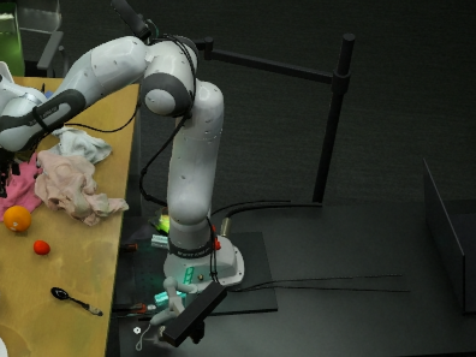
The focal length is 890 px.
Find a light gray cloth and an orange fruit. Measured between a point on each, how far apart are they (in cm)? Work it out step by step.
Light gray cloth: pixel (96, 149), depth ~ 264.8 cm
Orange fruit: pixel (17, 215), depth ~ 242.0 cm
Gap across the image ~ 27.6 cm
Depth gap = 264.8 - 242.0 = 22.8 cm
Straight-line distance = sqrt(gap across the image**2 + depth gap**2) = sqrt(27.6**2 + 22.8**2) = 35.8 cm
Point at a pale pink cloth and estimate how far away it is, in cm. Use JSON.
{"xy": [63, 191], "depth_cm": 247.1}
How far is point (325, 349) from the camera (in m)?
2.335
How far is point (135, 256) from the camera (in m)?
2.512
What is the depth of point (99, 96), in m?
2.033
